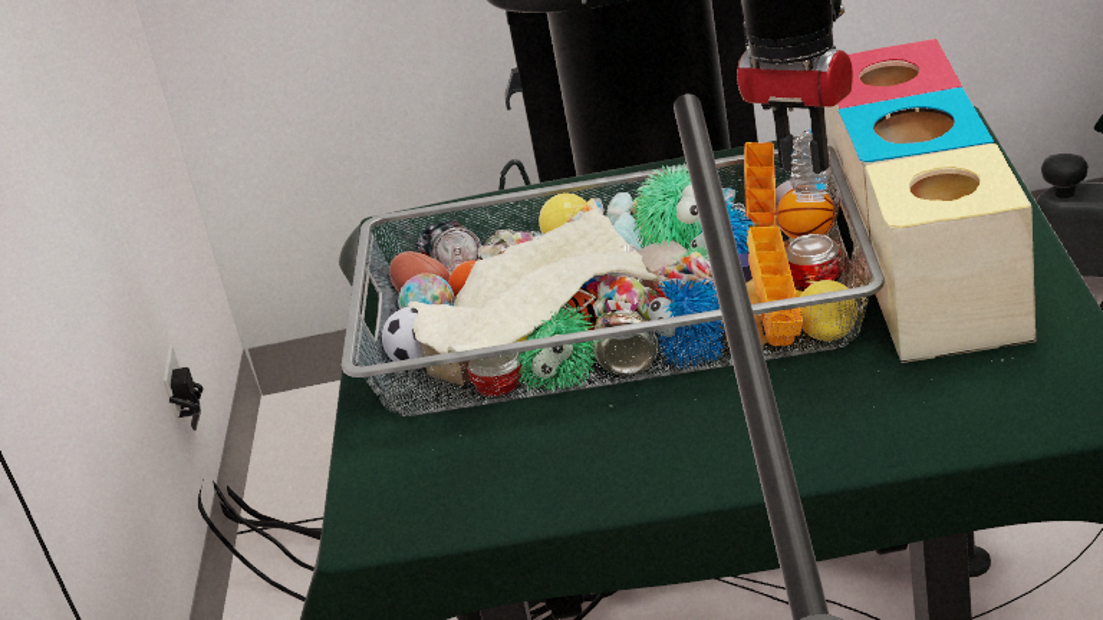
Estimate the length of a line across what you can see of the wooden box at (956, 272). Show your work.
True span ≈ 19.2 cm
Endpoints: (938, 153), (969, 351)
Apparent span = sqrt((969 - 938)^2 + (351 - 153)^2) = 200 px
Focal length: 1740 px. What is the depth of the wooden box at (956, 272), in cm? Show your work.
Depth = focal length * true span / apparent span = 1740 * 19.2 / 200 = 167.0 cm
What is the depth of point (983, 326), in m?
1.63
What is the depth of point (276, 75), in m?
2.90
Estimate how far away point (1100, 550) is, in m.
2.46
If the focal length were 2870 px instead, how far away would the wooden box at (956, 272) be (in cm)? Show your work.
Depth = focal length * true span / apparent span = 2870 * 19.2 / 200 = 275.5 cm
